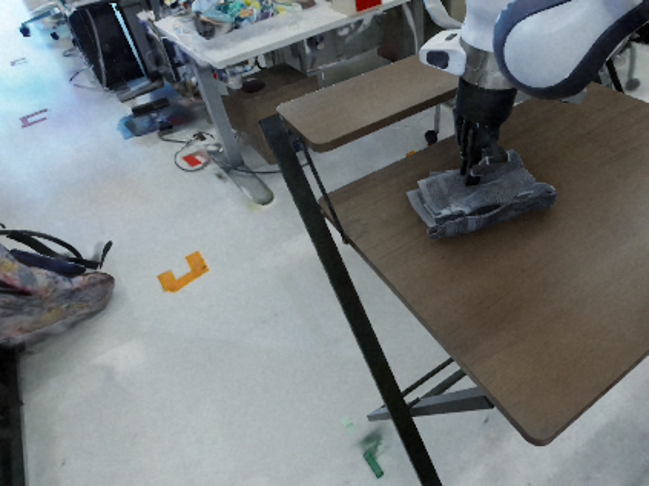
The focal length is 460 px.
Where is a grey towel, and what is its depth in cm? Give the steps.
Pixel: (464, 204)
Edge pixels: (415, 212), (533, 178)
Span in pixels = √((533 - 415)² + (212 - 178)²) = 123 px
Actual span ≈ 18.1 cm
Depth = focal length · actual span / span in pixels = 460 · 18.1 / 123 = 67.7 cm
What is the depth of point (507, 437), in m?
1.093
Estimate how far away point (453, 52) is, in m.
0.551
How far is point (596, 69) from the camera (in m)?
0.386
